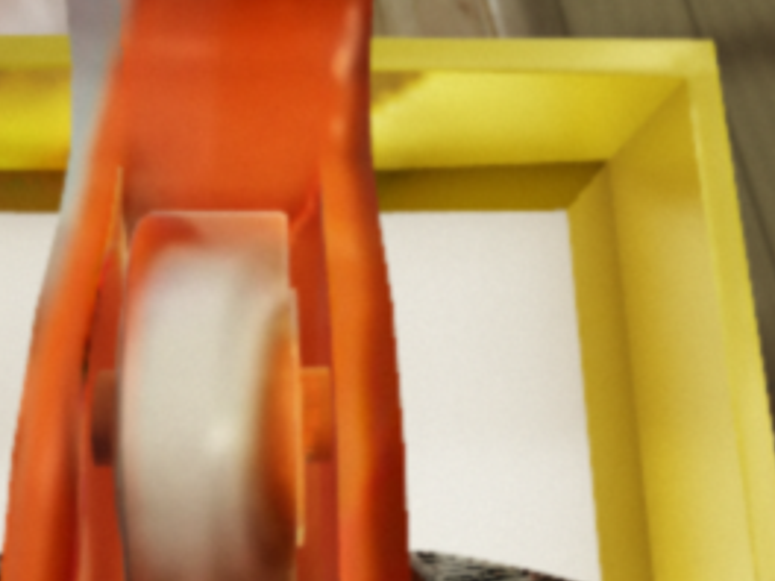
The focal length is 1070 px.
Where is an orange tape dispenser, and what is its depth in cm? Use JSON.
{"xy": [133, 514], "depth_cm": 11.5}
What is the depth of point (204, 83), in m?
0.163
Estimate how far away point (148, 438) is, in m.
0.115
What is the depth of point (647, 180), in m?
0.277
